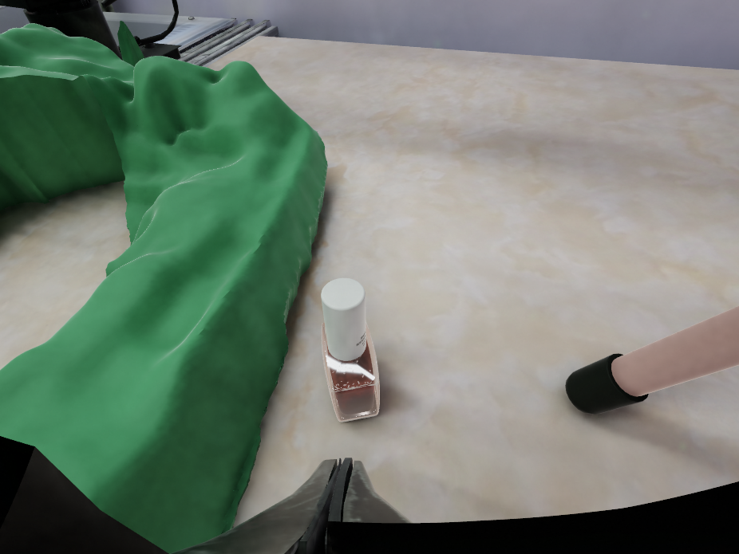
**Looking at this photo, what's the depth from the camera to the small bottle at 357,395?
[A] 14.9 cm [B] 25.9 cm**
[A] 14.9 cm

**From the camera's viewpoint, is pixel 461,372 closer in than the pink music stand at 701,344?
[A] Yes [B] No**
[B] No

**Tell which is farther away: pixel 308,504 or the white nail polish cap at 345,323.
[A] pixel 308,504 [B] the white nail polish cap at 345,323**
[B] the white nail polish cap at 345,323

